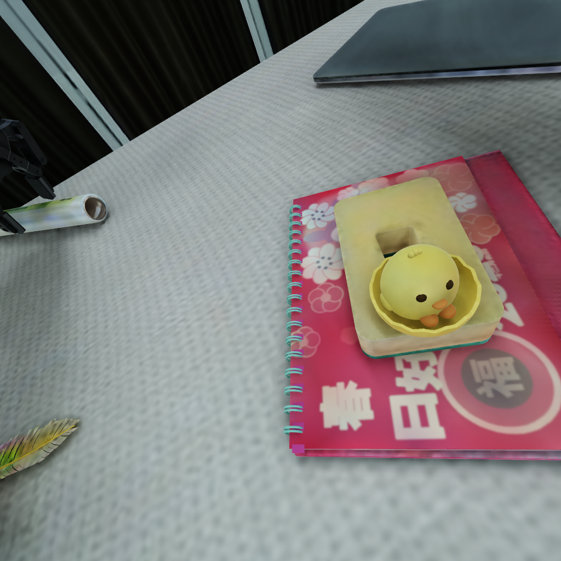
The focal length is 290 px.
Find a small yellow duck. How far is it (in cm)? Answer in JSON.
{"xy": [421, 279], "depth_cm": 12.3}
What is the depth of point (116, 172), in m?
0.496
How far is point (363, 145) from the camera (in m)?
0.311
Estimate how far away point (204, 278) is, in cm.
27.6
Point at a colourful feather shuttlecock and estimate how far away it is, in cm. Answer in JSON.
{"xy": [26, 456], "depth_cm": 22.0}
